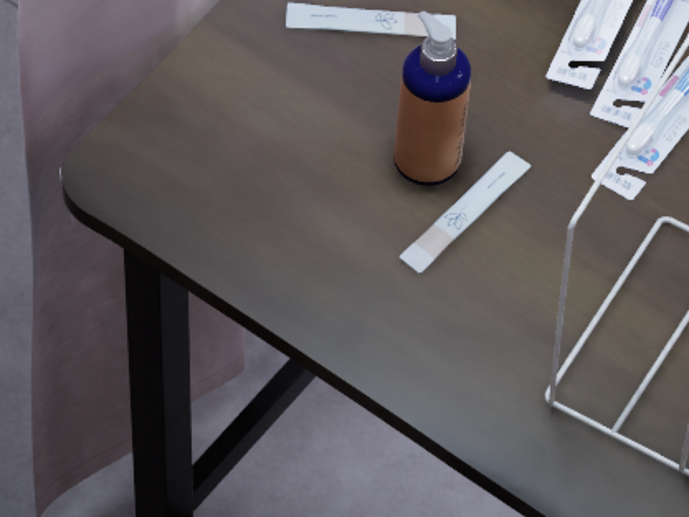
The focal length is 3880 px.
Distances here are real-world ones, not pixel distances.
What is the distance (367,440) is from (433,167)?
2.602 feet

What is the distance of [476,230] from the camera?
10.504 ft

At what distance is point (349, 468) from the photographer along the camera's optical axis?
3.929 meters

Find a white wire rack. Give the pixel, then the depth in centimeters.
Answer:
[676, 334], 314.5 centimeters

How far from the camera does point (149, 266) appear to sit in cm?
329.6

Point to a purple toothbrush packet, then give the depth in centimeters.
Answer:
[595,15], 328.0 centimeters

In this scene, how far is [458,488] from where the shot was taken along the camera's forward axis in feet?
12.857

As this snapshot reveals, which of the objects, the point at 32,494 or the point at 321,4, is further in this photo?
the point at 32,494

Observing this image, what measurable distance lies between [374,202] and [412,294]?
95mm

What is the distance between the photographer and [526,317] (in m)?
3.156

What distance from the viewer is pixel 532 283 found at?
317.5cm

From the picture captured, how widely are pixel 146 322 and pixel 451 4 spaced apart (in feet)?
1.260

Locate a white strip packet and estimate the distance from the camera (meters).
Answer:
[453,227], 3.197 meters

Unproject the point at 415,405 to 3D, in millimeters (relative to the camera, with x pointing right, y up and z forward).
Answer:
(57, -118, 3109)

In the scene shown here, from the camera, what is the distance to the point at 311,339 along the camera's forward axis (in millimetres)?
3141

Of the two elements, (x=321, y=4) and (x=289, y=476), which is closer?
(x=321, y=4)

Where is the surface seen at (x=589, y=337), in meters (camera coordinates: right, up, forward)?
(0.198, -0.064, 3.147)

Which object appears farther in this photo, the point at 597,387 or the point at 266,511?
the point at 266,511

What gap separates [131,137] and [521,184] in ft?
1.075

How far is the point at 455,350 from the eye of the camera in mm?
3138
